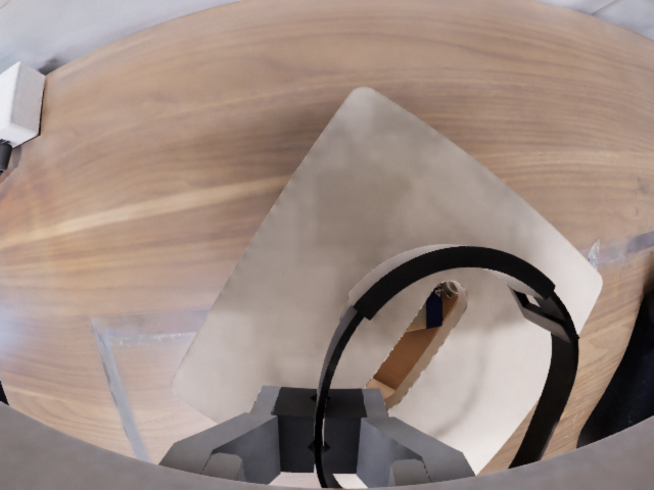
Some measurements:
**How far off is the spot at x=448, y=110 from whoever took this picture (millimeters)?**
225 millimeters or so.

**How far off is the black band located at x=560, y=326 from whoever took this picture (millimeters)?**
66 millimeters or so.

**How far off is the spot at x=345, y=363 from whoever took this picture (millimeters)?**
117 millimeters or so.

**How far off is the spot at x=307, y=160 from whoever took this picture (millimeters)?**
115 millimeters or so.

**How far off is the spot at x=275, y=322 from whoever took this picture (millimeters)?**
117 millimeters or so.

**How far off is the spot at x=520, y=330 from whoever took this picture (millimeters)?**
118 millimeters or so.

